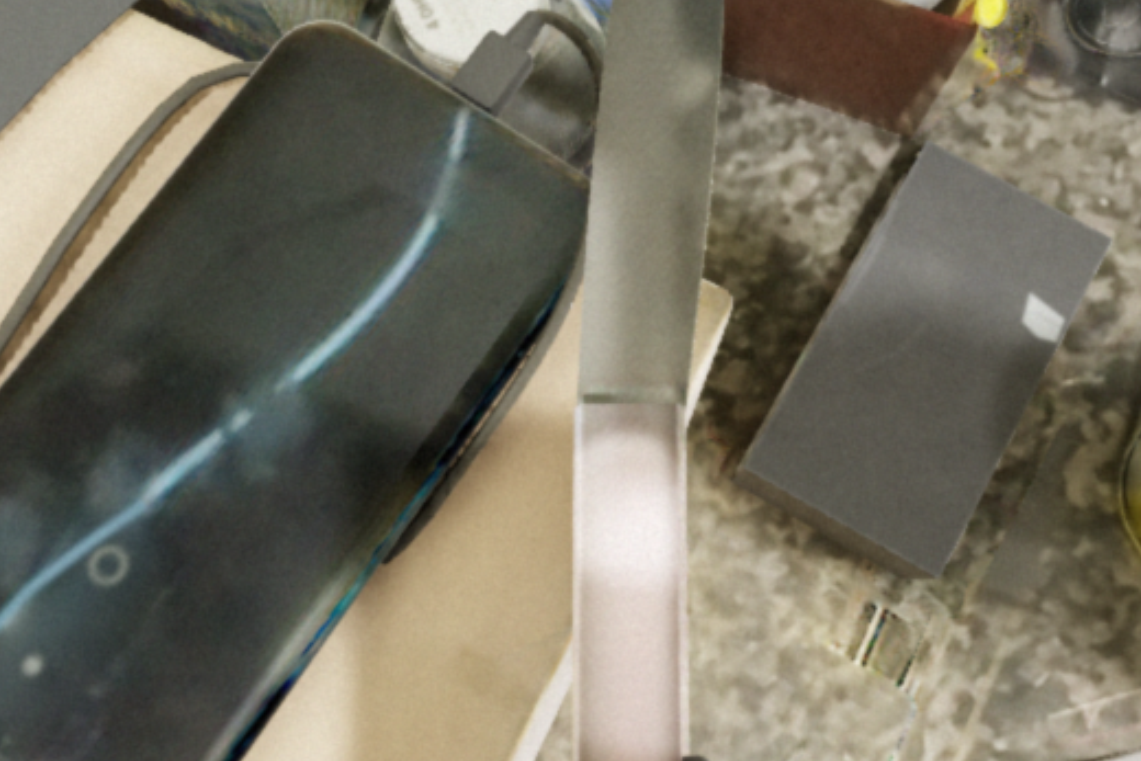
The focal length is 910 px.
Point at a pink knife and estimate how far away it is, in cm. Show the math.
Pixel: (641, 99)
Edge pixels: (575, 434), (686, 437)
Span in pixels = sqrt((686 - 575)^2 + (437 - 434)^2) = 111 px
Real span: about 1.4 cm
Depth = focal length * real span / span in pixels = 910 * 1.4 / 111 = 11.5 cm
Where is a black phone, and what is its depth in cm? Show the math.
Pixel: (306, 356)
Edge pixels: (63, 305), (396, 540)
Span in pixels = sqrt((396 - 63)^2 + (540 - 305)^2) = 408 px
Real span: about 7.0 cm
Depth = focal length * real span / span in pixels = 910 * 7.0 / 408 = 15.6 cm
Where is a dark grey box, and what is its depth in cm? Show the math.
Pixel: (938, 411)
Edge pixels: (829, 538), (1018, 188)
Span in pixels = sqrt((1018 - 829)^2 + (538 - 188)^2) = 398 px
Real span: about 19.3 cm
Depth = focal length * real span / span in pixels = 910 * 19.3 / 398 = 44.1 cm
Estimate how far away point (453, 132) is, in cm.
16.2
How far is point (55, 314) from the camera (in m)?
0.164
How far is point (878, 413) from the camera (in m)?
0.421
